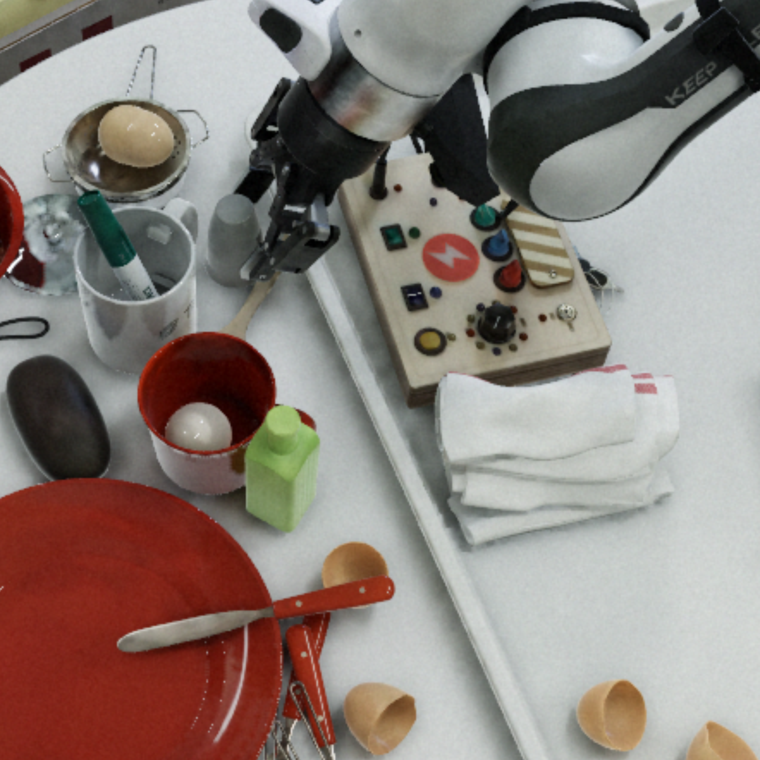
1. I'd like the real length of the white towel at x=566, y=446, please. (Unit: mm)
approx. 155 millimeters
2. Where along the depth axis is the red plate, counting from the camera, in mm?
approx. 954 millimeters
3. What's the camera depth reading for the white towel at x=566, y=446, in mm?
approx. 989 millimeters
